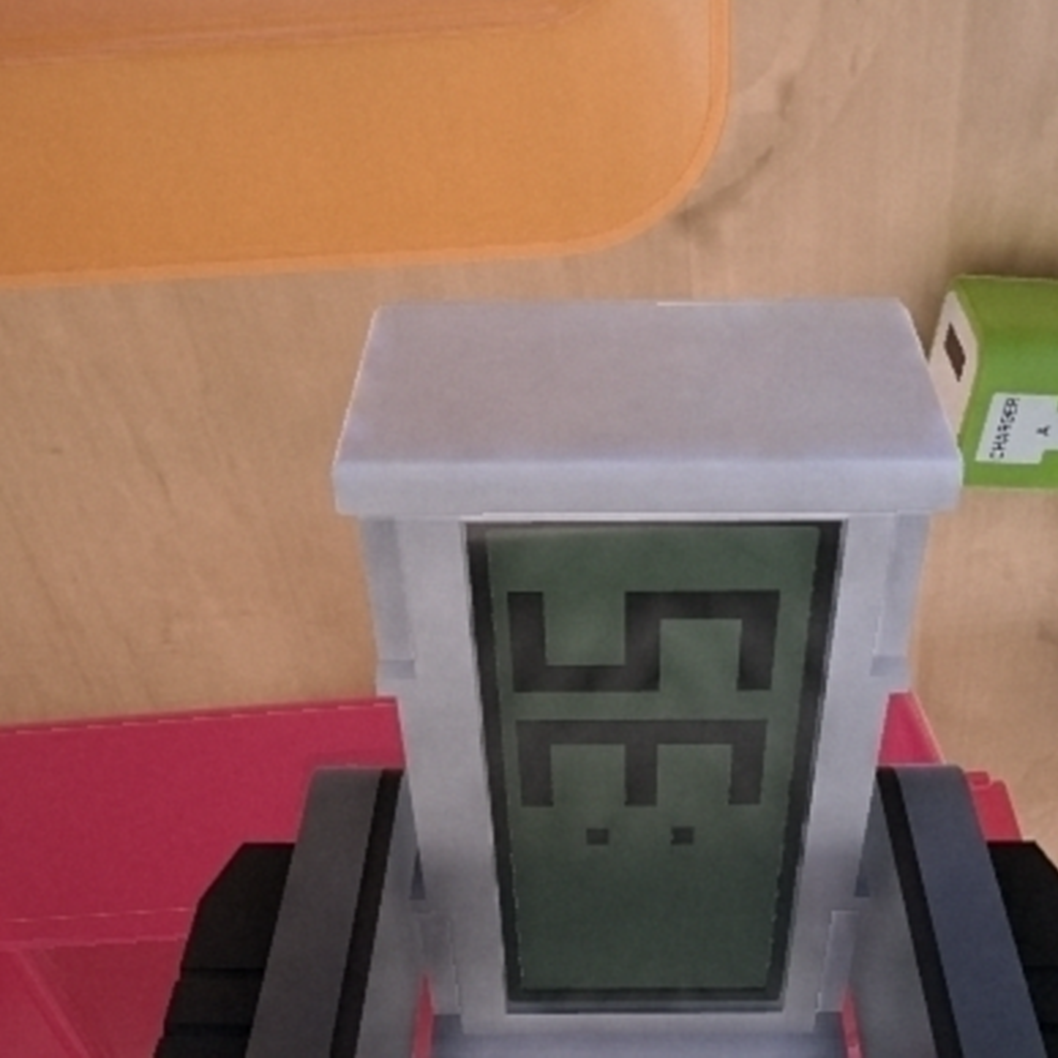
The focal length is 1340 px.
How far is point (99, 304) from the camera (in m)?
0.247
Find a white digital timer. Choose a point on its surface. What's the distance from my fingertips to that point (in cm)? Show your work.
Where the fingertips would meet: at (638, 900), depth ≈ 10.2 cm
White digital timer: at (633, 841), depth ≈ 9.4 cm
Forward = object depth - fingertip depth = 9.4 - 10.2 = -0.8 cm
Right of the fingertips ≈ -0.1 cm
Down from the fingertips ≈ -0.6 cm
Total distance = sqrt(forward^2 + right^2 + down^2) = sqrt((-0.8)^2 + (-0.1)^2 + (-0.6)^2) = 1.0 cm
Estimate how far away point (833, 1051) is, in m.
0.107
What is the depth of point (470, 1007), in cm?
10.6
